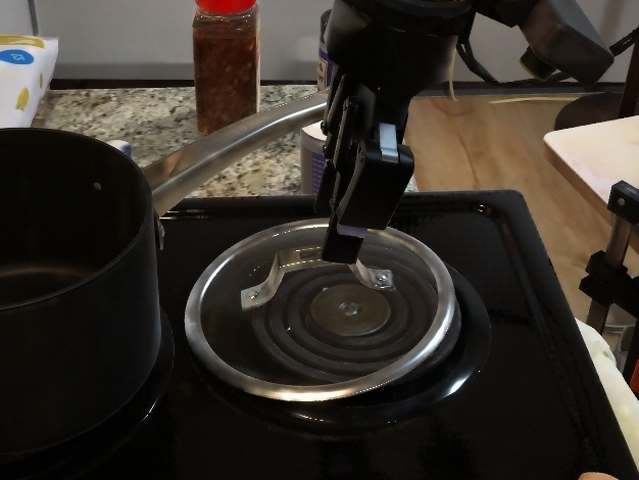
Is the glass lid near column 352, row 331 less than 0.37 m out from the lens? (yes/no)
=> No.
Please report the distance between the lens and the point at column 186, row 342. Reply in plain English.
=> The point at column 186, row 342 lies at roughly 0.685 m from the camera.
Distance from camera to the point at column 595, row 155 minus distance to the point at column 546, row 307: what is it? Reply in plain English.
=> Measured from the camera, the point at column 595, row 155 sits behind the point at column 546, row 307 by 0.403 m.
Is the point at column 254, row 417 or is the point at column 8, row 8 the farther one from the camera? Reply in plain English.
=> Out of the point at column 254, row 417 and the point at column 8, row 8, the one further from the camera is the point at column 8, row 8.
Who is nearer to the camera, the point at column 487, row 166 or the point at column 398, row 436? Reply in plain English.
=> Out of the point at column 487, row 166 and the point at column 398, row 436, closest to the camera is the point at column 398, row 436.
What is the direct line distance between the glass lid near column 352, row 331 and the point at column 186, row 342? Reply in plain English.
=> The 3D distance between the glass lid near column 352, row 331 and the point at column 186, row 342 comes to 0.112 m.
